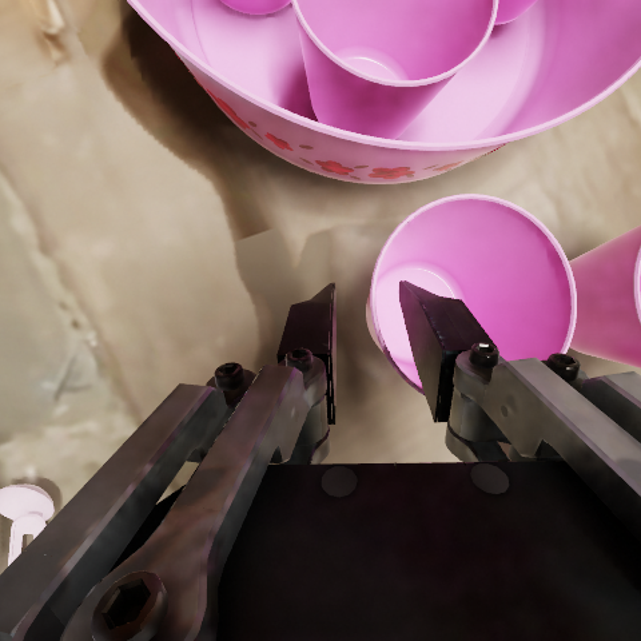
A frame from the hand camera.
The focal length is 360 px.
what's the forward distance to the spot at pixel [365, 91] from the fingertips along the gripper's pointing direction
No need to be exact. 4 cm
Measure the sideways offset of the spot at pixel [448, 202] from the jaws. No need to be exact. 3 cm to the right
